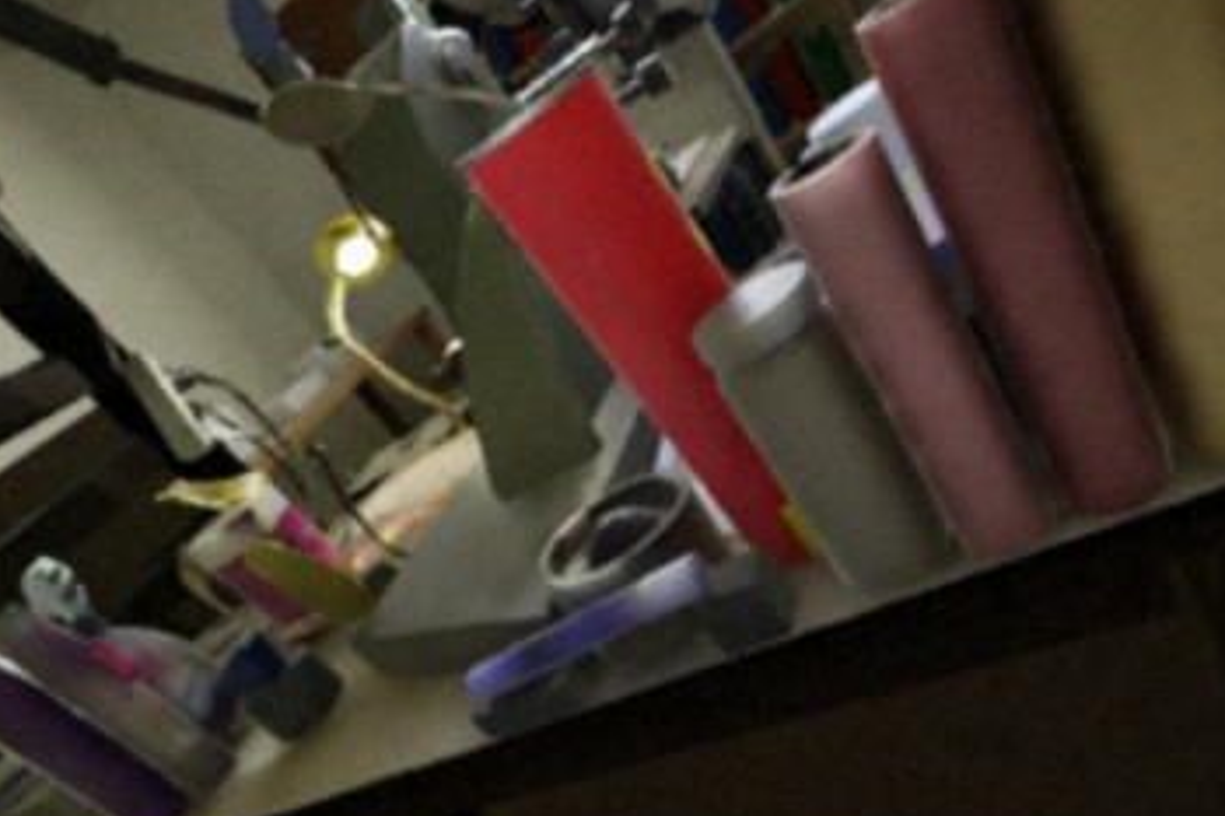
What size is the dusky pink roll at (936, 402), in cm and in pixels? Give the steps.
Physical size: about 17.2 cm
Opposite edges: (816, 150), (1009, 556)
Size in the image = sqrt((1009 - 816)^2 + (556 - 150)^2) = 450 px
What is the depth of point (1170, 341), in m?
0.289
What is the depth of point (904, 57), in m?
0.245
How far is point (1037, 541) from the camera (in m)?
0.337
